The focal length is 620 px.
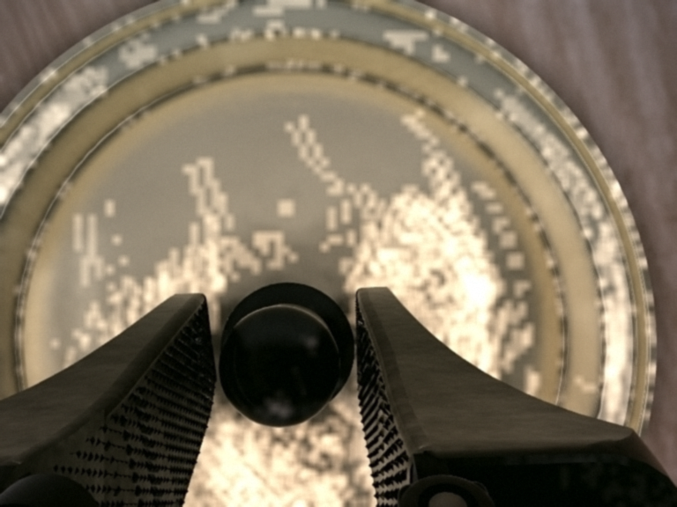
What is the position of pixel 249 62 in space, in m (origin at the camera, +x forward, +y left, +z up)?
(0.146, 0.021, 0.045)

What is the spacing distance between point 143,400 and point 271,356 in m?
0.030

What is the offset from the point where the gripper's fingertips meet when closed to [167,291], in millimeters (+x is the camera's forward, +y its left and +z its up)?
(12, 27, 7)

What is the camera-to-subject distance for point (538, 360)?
0.474ft

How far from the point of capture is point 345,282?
0.136 m

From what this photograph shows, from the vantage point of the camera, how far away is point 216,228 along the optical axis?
13.6 cm

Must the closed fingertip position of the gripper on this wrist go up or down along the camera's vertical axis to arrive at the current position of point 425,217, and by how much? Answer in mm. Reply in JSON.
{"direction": "up", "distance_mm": 23}

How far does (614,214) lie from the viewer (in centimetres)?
13.9

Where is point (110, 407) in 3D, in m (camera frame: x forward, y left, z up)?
(0.074, 0.027, -0.018)

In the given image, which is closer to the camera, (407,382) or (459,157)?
(407,382)

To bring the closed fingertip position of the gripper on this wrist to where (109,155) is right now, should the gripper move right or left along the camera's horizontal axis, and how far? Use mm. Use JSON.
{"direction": "left", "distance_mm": 43}

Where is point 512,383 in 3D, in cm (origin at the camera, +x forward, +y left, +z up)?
(14.2, -4.0, -3.0)

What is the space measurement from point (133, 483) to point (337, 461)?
0.064 meters

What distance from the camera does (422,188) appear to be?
14.0 centimetres

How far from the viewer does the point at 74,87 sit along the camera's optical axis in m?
0.140

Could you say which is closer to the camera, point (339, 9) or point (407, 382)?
point (407, 382)

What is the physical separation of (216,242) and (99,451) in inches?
2.80

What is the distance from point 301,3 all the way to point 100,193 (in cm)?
6.3

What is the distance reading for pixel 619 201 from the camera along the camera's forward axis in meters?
0.138

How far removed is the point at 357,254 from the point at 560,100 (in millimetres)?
57

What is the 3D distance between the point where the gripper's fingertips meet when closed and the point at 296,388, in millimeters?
16

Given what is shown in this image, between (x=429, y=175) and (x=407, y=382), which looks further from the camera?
(x=429, y=175)

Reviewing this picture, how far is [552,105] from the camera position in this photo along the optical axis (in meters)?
0.138

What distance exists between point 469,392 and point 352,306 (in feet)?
0.211

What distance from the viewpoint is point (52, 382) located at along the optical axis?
0.081 m
